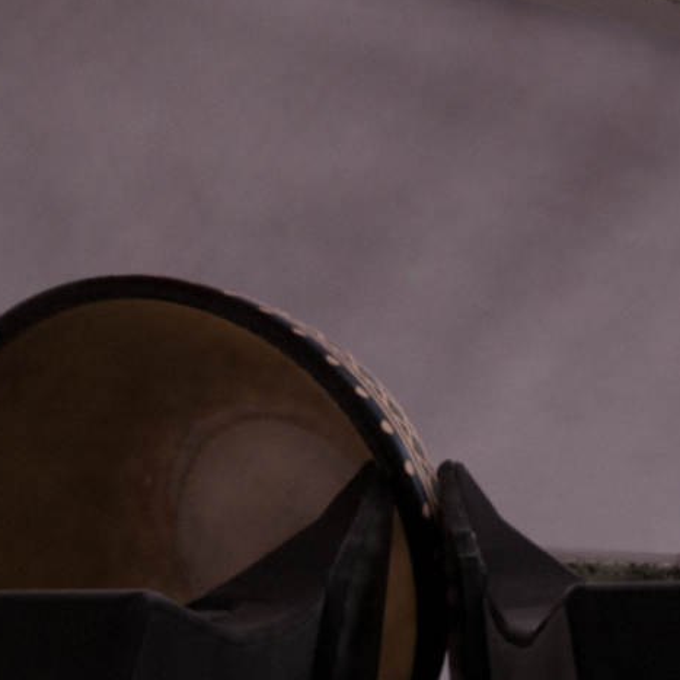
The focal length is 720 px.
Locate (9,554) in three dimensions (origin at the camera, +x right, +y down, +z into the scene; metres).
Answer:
(-0.072, 0.049, 0.175)

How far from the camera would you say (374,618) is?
115 mm

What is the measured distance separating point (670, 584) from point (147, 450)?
0.554 feet

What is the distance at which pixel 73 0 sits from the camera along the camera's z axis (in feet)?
0.954

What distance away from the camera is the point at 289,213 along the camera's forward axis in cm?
31.2

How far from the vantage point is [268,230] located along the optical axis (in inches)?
12.38

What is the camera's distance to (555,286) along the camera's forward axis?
31.9 centimetres

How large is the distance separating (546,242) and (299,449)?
18.3 cm

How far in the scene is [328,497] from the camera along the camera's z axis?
17.4 centimetres

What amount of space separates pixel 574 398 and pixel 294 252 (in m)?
0.146

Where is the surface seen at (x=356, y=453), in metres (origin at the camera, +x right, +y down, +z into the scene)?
(0.005, 0.027, 0.168)

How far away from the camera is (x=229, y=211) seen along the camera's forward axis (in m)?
0.312

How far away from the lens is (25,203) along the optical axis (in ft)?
1.025

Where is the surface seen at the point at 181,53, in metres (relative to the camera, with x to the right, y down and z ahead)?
(-0.055, -0.104, 0.295)

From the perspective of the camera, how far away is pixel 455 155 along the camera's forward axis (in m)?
0.303

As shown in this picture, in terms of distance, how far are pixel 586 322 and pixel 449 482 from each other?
0.221 meters
